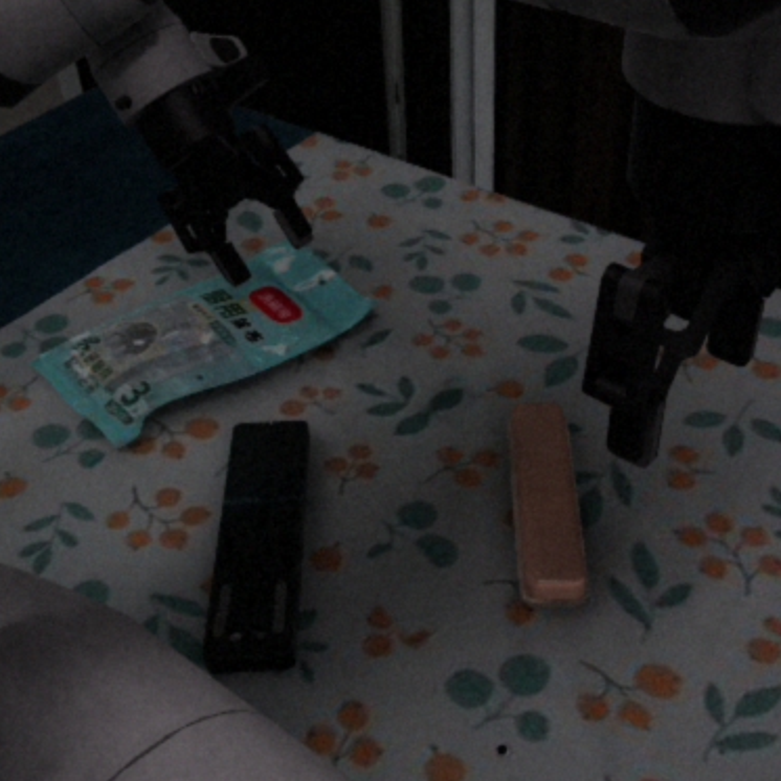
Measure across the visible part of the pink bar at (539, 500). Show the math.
Physical size: about 4.3 cm
Edge pixels: (517, 502), (575, 498)
Apparent size = sqrt((575 - 517)^2 + (502 - 498)^2) = 58 px
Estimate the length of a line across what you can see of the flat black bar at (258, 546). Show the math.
Physical size: about 6.3 cm
Edge pixels: (217, 544), (303, 550)
Apparent size = sqrt((303 - 217)^2 + (550 - 544)^2) = 86 px
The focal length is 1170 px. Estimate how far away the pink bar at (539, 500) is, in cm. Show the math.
Distance from the camera = focal length * physical size / apparent size = 1170 * 4.3 / 58 = 86.7 cm
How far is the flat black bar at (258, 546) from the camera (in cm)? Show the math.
Distance from the camera = focal length * physical size / apparent size = 1170 * 6.3 / 86 = 85.7 cm
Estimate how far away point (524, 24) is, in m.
1.364
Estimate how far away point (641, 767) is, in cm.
72.3
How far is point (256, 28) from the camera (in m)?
1.933
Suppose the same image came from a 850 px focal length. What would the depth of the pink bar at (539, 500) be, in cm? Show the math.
Distance from the camera = focal length * physical size / apparent size = 850 * 4.3 / 58 = 63.0 cm
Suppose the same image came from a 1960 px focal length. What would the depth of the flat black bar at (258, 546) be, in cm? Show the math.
Distance from the camera = focal length * physical size / apparent size = 1960 * 6.3 / 86 = 143.6 cm
